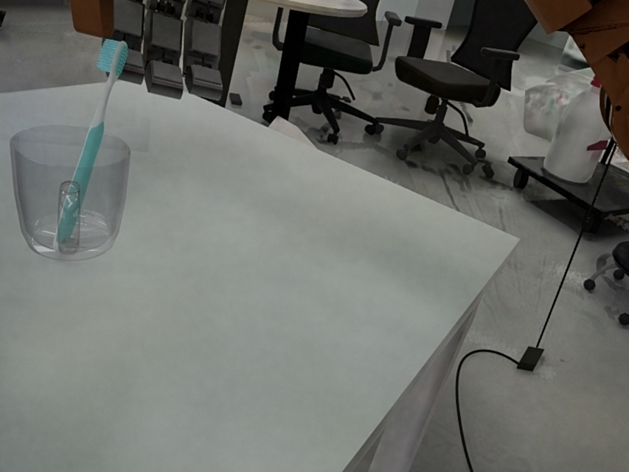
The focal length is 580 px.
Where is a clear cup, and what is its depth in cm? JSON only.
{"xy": [47, 161], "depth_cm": 46.3}
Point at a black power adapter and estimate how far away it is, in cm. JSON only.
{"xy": [527, 362], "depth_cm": 176.2}
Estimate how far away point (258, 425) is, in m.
0.358
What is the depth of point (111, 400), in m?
0.347
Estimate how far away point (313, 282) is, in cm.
51.2
